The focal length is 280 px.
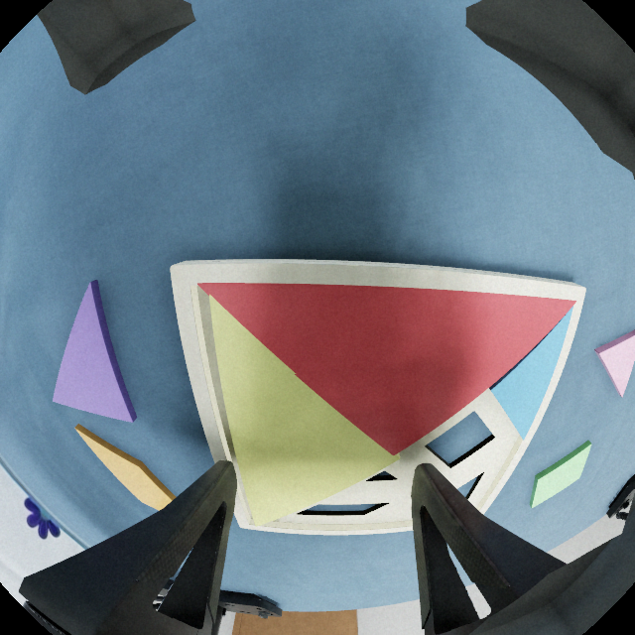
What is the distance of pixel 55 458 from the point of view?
0.13m

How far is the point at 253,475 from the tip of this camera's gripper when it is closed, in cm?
2.9

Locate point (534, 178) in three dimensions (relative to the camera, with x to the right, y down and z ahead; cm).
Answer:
(6.7, -4.3, 6.3)

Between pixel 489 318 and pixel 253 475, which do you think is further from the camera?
pixel 253 475

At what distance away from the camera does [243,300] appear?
0.07 metres

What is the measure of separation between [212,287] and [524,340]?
3.74 inches

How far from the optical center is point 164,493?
11.4 cm

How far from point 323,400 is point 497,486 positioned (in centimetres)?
10.6

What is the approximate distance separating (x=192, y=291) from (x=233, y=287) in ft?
0.04

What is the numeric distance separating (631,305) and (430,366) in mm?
116

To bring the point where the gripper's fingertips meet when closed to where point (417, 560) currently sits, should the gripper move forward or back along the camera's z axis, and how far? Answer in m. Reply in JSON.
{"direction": "back", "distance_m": 0.021}

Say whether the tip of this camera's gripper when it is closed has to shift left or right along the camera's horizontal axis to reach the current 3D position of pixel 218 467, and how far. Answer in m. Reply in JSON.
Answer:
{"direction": "left", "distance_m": 0.036}

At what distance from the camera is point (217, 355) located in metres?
0.08

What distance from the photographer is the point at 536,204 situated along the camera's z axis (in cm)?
6.6

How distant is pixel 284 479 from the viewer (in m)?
0.10

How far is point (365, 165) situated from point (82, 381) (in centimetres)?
13.2

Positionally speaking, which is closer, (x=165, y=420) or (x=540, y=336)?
(x=540, y=336)

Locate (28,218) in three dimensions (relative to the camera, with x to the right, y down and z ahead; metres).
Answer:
(-0.119, -0.041, 0.069)

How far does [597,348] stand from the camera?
0.08m

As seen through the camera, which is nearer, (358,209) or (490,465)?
(358,209)

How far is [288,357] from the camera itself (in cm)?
7.8

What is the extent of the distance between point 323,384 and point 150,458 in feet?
0.33

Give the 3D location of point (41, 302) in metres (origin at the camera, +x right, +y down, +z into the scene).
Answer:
(-0.119, -0.007, 0.082)

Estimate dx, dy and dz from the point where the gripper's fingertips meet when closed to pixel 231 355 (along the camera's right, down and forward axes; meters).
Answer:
(-0.027, -0.046, -0.012)

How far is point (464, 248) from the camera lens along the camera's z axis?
72 mm
